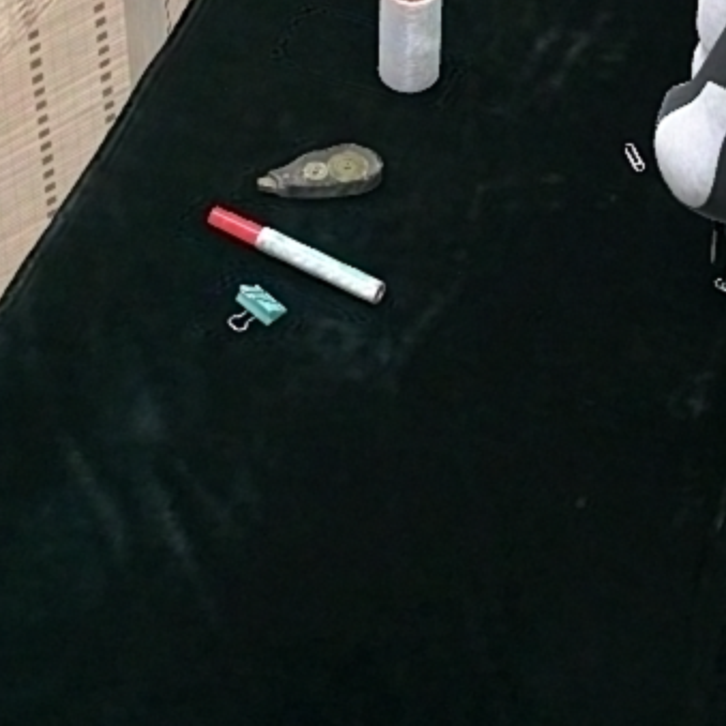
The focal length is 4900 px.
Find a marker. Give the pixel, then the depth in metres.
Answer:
(354,277), 3.572 metres

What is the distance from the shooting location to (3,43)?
412.4 cm

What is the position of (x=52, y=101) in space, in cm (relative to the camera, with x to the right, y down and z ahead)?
(-26.8, -22.5, 421.7)

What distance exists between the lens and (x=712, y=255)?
357.8 cm

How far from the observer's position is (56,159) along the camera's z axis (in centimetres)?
427.2

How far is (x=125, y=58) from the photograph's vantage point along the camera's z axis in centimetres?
424.4

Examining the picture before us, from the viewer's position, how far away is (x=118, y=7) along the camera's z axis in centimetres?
419.3

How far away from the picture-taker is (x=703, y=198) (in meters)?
3.266

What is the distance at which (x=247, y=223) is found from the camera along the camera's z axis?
3605 millimetres

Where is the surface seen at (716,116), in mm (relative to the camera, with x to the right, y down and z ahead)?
(233, -162, 3224)

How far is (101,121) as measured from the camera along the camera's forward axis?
168.45 inches
